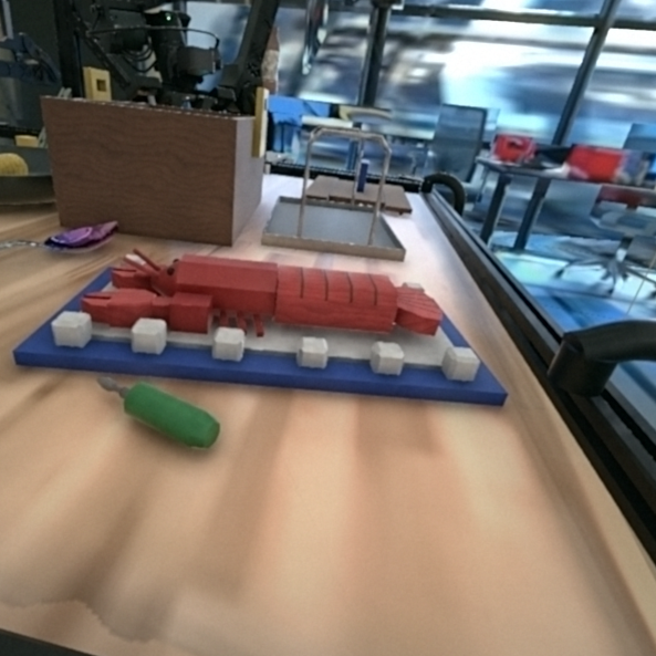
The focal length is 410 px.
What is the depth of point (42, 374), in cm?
18.7
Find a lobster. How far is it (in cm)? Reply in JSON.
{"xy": [251, 285], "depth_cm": 21.5}
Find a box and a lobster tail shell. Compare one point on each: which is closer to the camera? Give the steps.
Box: pixel (91, 144), depth ≈ 34.5 cm
Lobster tail shell: pixel (340, 289), depth ≈ 21.6 cm
Comparison: 21.6 < 34.5
Answer: lobster tail shell
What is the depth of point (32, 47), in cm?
103.0
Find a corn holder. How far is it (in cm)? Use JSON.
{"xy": [191, 429], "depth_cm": 14.9}
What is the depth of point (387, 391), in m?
0.197
